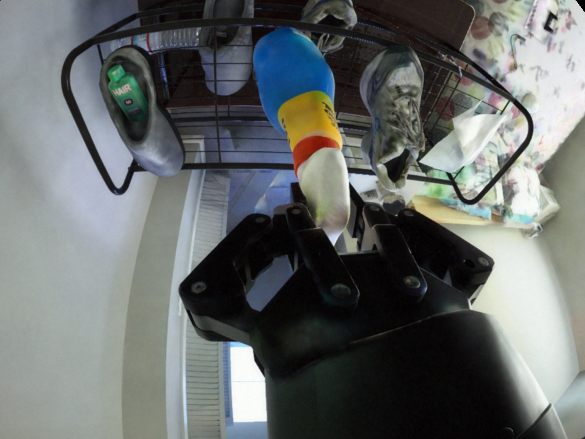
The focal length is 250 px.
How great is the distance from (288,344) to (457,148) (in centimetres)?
54.4

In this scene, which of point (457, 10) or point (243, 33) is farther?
point (457, 10)

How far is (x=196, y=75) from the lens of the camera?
596 millimetres

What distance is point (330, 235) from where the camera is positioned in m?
0.147

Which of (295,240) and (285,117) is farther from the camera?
(285,117)

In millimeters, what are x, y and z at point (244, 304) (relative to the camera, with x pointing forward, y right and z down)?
(82, -16, 29)

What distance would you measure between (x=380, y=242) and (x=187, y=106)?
0.764 metres

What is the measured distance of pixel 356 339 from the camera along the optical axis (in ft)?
0.214

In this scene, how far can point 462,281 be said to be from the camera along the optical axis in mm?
88

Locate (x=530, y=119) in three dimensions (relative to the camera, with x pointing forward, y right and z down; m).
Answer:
(0.320, 0.482, -0.208)

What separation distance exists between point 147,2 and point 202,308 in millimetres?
723

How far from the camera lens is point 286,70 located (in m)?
0.193

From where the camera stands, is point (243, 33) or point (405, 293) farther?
point (243, 33)

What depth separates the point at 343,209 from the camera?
0.135 m

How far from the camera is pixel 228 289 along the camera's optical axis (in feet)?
0.278

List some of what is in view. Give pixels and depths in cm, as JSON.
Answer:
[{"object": "small green bottle", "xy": [126, 90], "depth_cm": 27.1}, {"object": "sneaker", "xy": [394, 158], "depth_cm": 46.1}, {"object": "black shoe rack", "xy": [251, 22], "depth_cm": 26.5}, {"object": "blue spray bottle", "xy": [279, 59], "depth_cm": 19.7}, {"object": "crumpled white paper towel", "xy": [450, 152], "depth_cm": 45.9}]

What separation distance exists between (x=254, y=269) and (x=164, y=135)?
32.9 centimetres

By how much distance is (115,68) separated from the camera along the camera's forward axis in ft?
0.796
